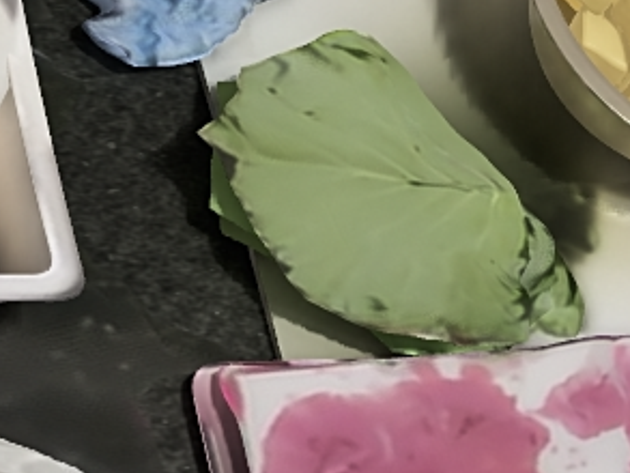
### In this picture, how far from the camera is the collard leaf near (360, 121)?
approximately 4.5 ft

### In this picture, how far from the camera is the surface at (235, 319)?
approximately 4.3 ft

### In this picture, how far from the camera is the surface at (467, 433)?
approximately 4.3 ft

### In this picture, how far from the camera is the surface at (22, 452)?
approximately 3.6 ft

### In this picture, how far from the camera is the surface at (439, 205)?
approximately 4.5 ft

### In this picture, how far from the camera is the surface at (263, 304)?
approximately 4.4 ft

